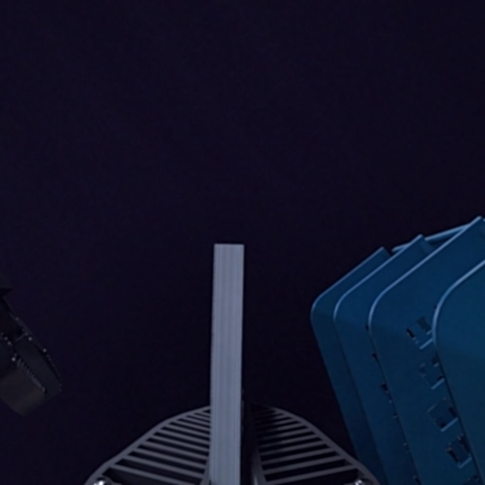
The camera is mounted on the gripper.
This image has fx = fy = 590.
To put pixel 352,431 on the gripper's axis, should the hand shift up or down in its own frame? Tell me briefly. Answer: It's down.
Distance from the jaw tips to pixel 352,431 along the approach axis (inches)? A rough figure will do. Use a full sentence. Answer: The axial distance from the jaws to pixel 352,431 is 11 in.
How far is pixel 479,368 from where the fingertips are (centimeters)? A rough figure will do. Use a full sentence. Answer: From the end effector fingertips to pixel 479,368 it is 10 cm.
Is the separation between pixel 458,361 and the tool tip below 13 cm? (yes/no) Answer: Yes.
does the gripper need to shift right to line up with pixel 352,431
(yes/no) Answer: Yes.
